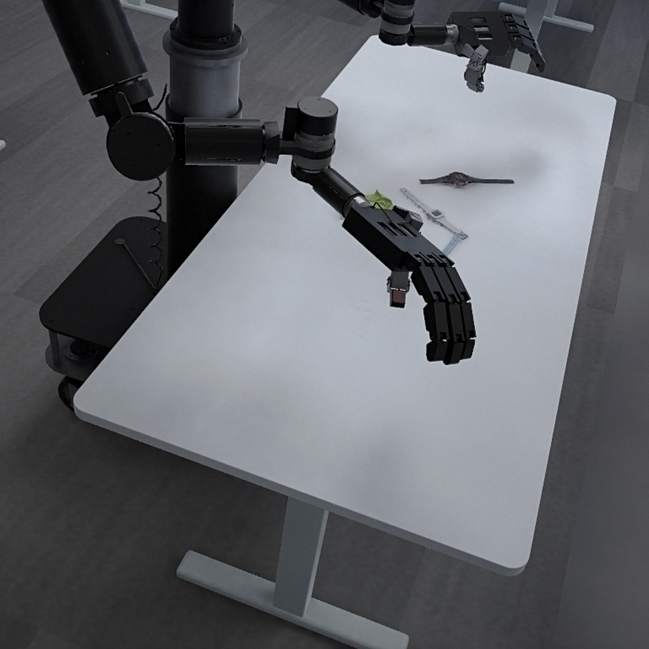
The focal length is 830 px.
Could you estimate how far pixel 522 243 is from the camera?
1928mm

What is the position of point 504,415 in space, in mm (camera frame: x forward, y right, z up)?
(1517, 329, -166)

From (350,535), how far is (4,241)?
1.623m

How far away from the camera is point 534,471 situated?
1.426m

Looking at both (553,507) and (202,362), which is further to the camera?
(553,507)

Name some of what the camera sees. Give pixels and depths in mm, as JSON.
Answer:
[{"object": "black watch", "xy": [462, 180], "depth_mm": 2077}, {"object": "white watch", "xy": [436, 214], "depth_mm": 1956}]

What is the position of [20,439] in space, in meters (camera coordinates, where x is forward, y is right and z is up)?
(2.288, -0.835, -0.315)

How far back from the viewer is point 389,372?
156.3 centimetres

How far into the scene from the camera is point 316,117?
4.428ft

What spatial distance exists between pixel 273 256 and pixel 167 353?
1.205ft

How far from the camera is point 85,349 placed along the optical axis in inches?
86.43

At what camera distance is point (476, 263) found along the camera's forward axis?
185.1 cm

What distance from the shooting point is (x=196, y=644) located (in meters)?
1.918

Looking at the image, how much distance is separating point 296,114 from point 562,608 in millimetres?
1442

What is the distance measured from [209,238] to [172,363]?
0.387m

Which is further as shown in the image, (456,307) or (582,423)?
(582,423)

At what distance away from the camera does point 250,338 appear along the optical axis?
1586 millimetres

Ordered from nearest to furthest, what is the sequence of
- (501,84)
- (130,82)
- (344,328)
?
1. (130,82)
2. (344,328)
3. (501,84)
